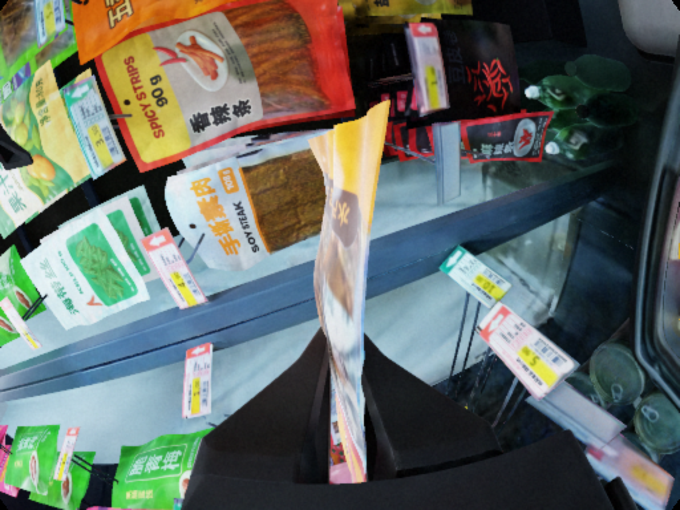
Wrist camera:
Q1. How far the fingers are from the price tag located at (168, 268)? (Unit: cm) A rough figure will do. Return JSON.
A1. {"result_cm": 24}

